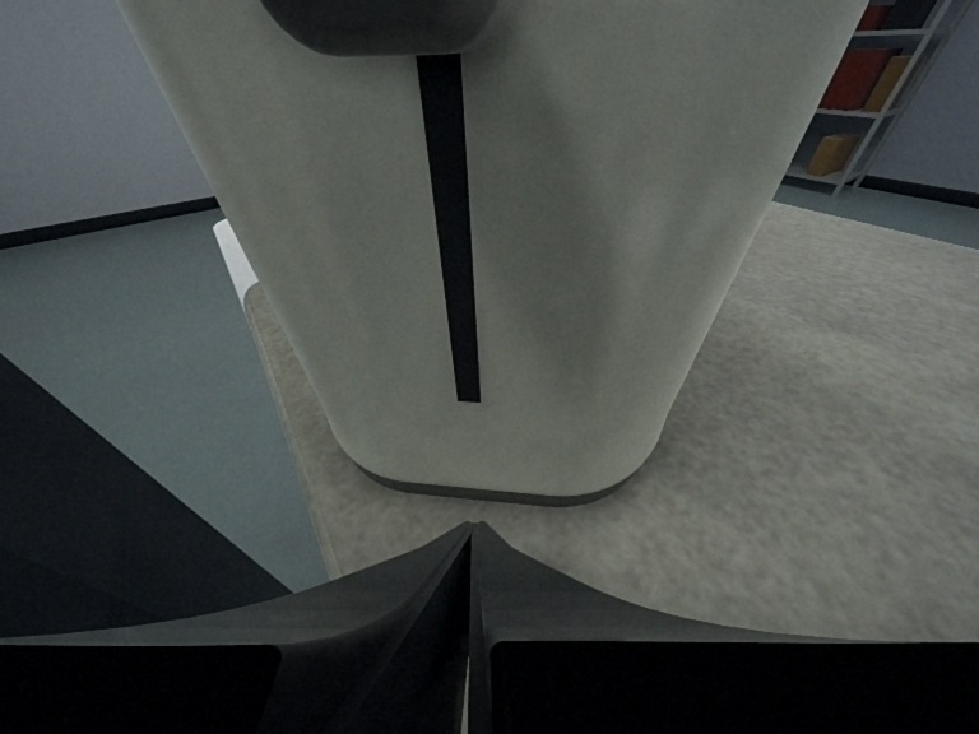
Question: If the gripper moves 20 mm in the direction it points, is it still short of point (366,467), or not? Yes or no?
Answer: yes

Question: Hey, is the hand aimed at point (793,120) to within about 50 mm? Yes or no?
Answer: no

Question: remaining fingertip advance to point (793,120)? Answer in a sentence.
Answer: Along where the gripper points, the separation between its tips and point (793,120) is 7 mm.

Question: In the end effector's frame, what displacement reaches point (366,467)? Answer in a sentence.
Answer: Using the gripper's own axes, the move from the fingertips to point (366,467) is 42 mm left, 12 mm down and 41 mm forward.

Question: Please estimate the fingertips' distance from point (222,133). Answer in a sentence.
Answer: The straight-line distance between the gripper tips and point (222,133) is 100 mm.

